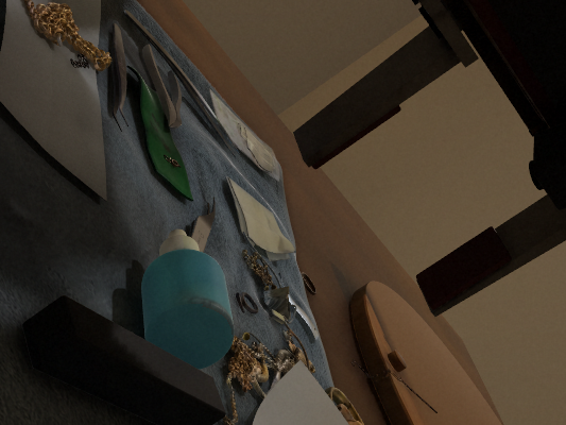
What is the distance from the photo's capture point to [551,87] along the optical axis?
0.413m

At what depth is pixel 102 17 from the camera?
2.195 feet

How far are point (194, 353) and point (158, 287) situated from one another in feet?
0.098

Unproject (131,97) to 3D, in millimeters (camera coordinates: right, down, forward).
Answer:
(-88, -66, 625)

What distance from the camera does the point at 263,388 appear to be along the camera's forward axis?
53.1 centimetres

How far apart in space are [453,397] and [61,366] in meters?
0.617

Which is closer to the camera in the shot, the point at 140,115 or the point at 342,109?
the point at 342,109

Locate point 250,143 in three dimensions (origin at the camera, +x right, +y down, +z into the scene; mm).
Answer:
(-24, -50, 787)

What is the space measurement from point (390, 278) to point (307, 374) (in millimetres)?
535

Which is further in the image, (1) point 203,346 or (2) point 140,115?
(2) point 140,115

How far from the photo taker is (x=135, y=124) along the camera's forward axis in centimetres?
60.7

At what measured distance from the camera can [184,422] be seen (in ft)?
1.321

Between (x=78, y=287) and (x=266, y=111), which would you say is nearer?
(x=78, y=287)

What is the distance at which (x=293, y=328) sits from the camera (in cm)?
64.9

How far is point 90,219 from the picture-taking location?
18.24 inches

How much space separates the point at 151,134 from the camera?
1.983 ft

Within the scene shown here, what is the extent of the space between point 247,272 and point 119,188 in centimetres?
13.5
